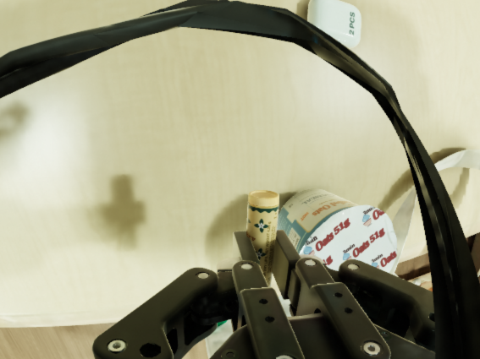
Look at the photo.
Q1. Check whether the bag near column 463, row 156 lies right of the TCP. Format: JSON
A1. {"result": true}

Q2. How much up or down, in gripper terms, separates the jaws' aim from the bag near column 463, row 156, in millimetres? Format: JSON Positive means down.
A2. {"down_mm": -44}

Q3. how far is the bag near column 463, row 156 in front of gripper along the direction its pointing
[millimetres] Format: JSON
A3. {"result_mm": 119}

